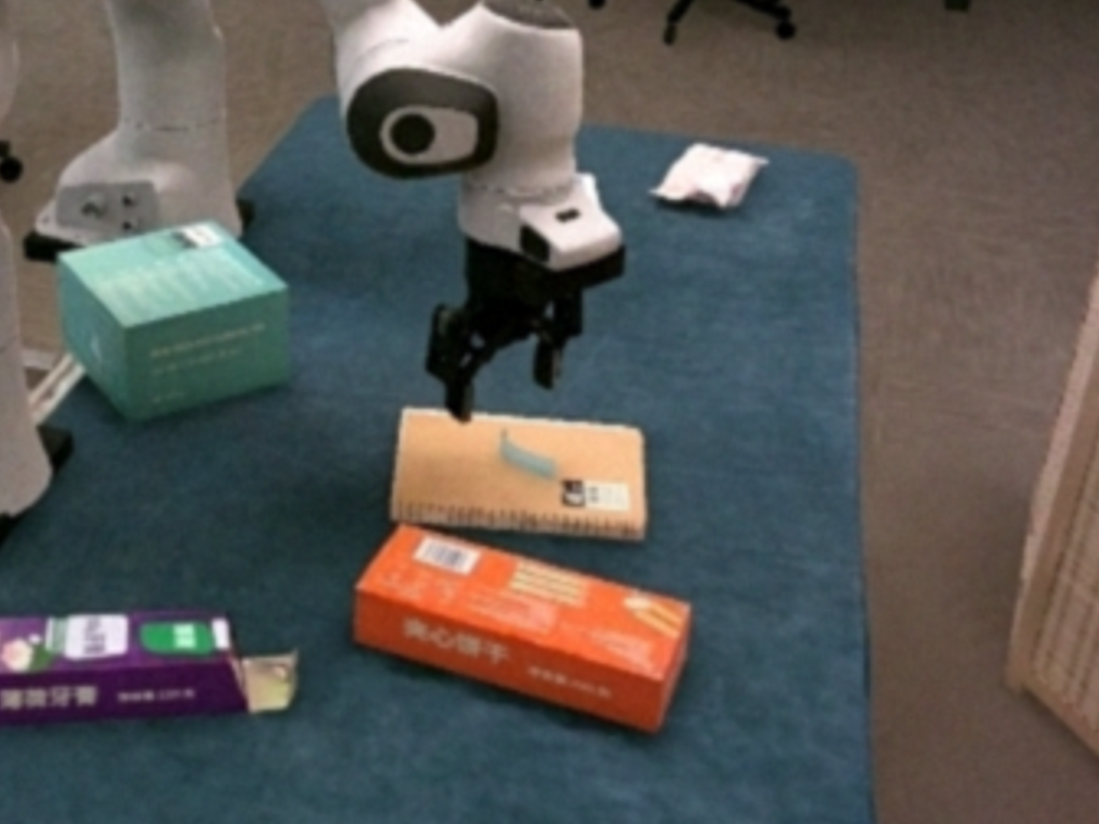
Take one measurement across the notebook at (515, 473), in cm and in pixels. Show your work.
Physical size ~ 21.0 cm
Edges: (396, 463), (644, 484)
Size in the image = sqrt((644 - 396)**2 + (484 - 463)**2) = 249 px
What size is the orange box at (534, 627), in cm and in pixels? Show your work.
Physical size ~ 23.4 cm
Edges: (363, 576), (680, 671)
Size in the image = sqrt((680 - 363)**2 + (671 - 576)**2) = 331 px
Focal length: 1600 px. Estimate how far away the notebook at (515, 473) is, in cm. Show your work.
Distance = focal length * physical size / size in the image = 1600 * 21.0 / 249 = 134.9 cm
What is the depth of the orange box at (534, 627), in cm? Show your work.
Distance = focal length * physical size / size in the image = 1600 * 23.4 / 331 = 113.1 cm
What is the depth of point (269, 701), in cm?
111.6
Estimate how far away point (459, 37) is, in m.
1.149
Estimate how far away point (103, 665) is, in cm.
108.8
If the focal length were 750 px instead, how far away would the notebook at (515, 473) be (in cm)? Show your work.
Distance = focal length * physical size / size in the image = 750 * 21.0 / 249 = 63.3 cm
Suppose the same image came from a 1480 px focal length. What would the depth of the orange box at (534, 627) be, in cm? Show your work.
Distance = focal length * physical size / size in the image = 1480 * 23.4 / 331 = 104.6 cm
